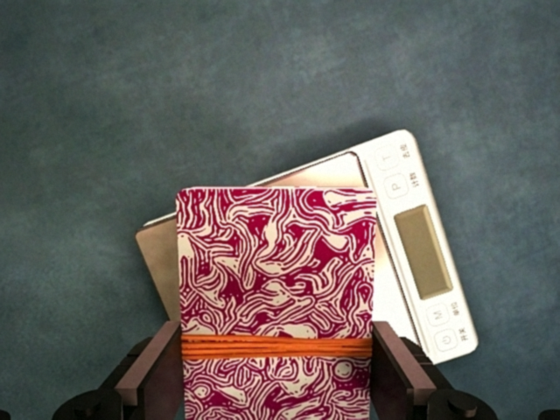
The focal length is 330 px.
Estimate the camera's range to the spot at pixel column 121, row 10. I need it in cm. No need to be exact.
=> 15 cm
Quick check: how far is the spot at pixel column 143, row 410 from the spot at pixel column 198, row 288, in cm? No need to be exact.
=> 3 cm
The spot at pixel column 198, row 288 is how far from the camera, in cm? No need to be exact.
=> 10 cm
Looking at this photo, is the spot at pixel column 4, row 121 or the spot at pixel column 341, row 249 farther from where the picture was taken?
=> the spot at pixel column 4, row 121
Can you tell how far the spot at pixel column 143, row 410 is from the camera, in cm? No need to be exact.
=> 7 cm
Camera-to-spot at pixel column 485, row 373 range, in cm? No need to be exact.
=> 17 cm
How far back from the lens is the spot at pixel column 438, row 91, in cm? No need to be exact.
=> 15 cm
